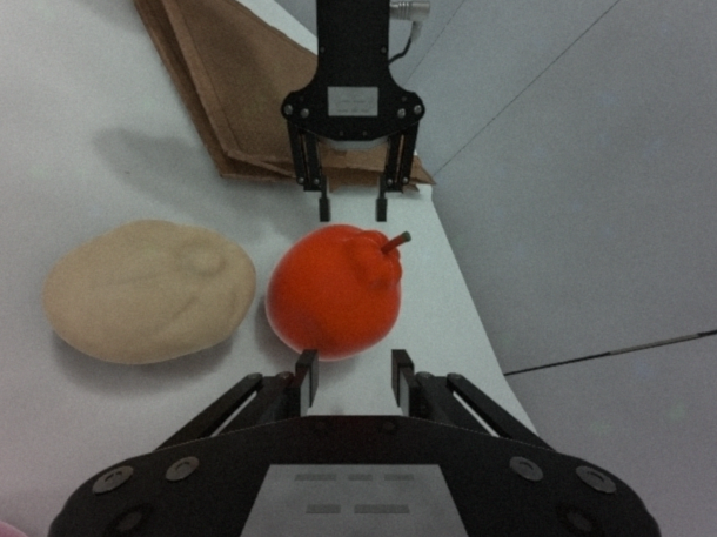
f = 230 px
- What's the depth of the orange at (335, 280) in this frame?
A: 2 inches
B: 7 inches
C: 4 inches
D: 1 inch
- C
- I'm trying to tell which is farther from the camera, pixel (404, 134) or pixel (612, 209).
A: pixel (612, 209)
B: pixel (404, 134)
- A
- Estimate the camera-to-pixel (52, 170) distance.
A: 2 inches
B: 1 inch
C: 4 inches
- C
